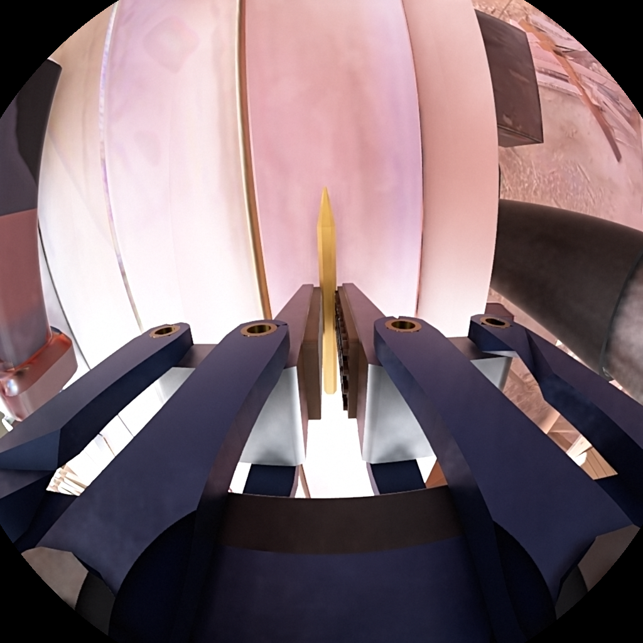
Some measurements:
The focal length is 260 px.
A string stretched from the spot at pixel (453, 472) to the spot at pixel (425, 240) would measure 0.11 m.
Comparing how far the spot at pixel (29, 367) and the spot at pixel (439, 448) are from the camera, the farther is the spot at pixel (29, 367).
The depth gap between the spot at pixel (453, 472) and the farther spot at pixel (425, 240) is 0.10 m.
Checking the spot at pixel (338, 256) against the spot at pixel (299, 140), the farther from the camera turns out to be the spot at pixel (338, 256).
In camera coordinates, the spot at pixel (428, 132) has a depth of 0.09 m.
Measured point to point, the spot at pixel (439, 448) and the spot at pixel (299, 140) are 0.11 m apart.
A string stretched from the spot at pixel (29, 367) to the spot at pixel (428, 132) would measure 0.24 m.
